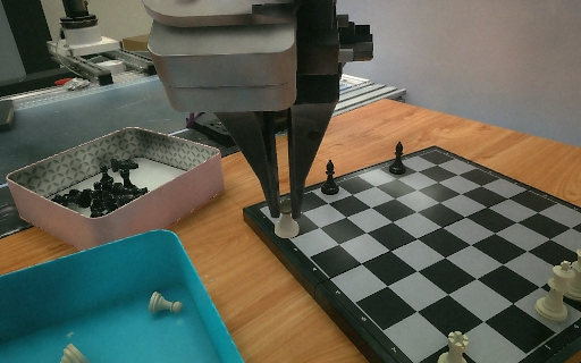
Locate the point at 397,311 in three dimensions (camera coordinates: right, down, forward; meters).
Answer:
(0.078, 0.095, 0.308)

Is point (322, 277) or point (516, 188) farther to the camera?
point (516, 188)

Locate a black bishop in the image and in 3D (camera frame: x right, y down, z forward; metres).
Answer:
(398, 167), at (0.126, -0.016, 0.491)

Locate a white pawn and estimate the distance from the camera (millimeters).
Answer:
(281, 230), 276 millimeters

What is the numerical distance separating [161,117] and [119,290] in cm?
45.6

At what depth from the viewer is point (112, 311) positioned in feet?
1.11

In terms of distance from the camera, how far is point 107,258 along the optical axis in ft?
1.07

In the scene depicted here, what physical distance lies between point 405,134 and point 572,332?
0.40m

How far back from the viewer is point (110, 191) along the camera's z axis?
0.49 m

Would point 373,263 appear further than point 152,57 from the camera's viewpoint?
Yes

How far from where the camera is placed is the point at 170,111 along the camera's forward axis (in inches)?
30.31

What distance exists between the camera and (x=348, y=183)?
47.9cm

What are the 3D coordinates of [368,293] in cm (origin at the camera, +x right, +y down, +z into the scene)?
(6.0, 8.6, 32.5)

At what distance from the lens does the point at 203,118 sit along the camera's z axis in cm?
68.3

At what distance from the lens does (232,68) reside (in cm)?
11.9

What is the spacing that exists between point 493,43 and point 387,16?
0.707 feet

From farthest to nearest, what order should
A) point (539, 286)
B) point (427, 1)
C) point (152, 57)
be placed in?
point (427, 1)
point (539, 286)
point (152, 57)

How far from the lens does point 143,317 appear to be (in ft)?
1.09

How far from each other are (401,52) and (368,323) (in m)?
0.65
